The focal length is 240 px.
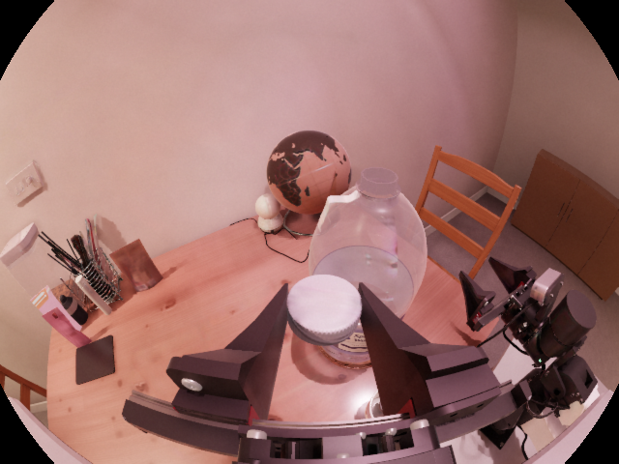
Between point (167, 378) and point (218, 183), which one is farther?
point (218, 183)

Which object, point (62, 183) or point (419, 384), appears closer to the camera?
point (419, 384)

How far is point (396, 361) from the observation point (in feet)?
0.28

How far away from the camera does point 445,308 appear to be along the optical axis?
0.48 m

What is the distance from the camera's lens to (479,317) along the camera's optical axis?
0.805ft

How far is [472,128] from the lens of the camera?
134.2 centimetres

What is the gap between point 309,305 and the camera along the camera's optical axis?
12.3cm

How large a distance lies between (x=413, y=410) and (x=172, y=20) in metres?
0.74

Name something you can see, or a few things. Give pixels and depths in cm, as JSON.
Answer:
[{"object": "brown packet", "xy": [133, 258], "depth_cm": 50.7}, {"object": "thin black slab", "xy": [86, 356], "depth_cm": 37.0}, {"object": "chair", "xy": [478, 251], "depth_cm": 79.6}]

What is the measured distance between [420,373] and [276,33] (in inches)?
29.62

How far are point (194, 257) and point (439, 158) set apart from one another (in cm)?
99.7

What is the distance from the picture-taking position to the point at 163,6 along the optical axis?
304 mm

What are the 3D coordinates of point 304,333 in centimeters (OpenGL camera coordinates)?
(-0.3, -5.2, -11.5)

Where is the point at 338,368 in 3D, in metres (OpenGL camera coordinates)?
(0.058, -0.267, -0.408)

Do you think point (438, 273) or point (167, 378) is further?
point (438, 273)

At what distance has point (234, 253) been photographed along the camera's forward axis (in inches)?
26.37

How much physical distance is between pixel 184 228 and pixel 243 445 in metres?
0.75

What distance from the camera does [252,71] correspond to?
53.6 cm
